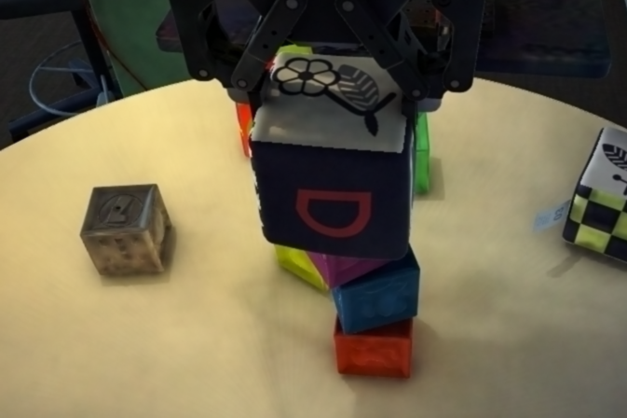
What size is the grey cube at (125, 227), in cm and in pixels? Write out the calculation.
True size ≈ 7.6 cm
Endpoints: (123, 185), (128, 273)
Size in the image = √((128 - 123)² + (273 - 185)²) = 88 px
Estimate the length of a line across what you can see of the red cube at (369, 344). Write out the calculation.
True size ≈ 5.5 cm
Endpoints: (334, 342), (411, 348)
Size in the image = √((411 - 334)² + (348 - 342)²) = 77 px
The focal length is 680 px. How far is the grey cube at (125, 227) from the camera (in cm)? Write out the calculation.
Depth = focal length · true size / size in the image = 680 · 7.6 / 88 = 58.7 cm
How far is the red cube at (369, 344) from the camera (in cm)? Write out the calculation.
Depth = focal length · true size / size in the image = 680 · 5.5 / 77 = 48.6 cm
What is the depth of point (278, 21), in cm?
30.3
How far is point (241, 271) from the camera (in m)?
0.585
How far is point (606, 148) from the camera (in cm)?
55.7
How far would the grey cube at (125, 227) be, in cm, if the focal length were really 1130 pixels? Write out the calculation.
Depth = focal length · true size / size in the image = 1130 · 7.6 / 88 = 97.6 cm
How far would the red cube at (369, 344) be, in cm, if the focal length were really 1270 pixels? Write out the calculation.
Depth = focal length · true size / size in the image = 1270 · 5.5 / 77 = 90.7 cm
